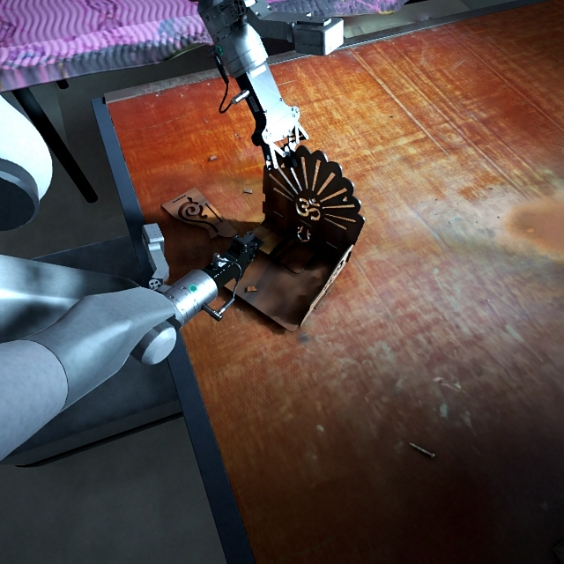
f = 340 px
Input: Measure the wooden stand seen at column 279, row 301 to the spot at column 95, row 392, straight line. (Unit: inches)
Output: 18.4 inches
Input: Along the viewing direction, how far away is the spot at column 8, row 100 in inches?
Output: 17.1 inches
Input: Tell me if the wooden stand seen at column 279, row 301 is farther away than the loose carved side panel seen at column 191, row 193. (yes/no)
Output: No
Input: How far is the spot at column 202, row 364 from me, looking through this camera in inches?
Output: 22.6 inches
